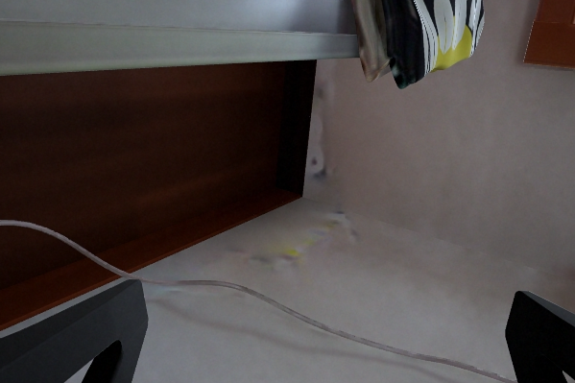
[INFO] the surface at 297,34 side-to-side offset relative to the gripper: 1.8 cm left.
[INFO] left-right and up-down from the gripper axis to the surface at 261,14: 3.9 cm left, 4.9 cm up.
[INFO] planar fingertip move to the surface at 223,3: 5.6 cm left, 5.7 cm up.
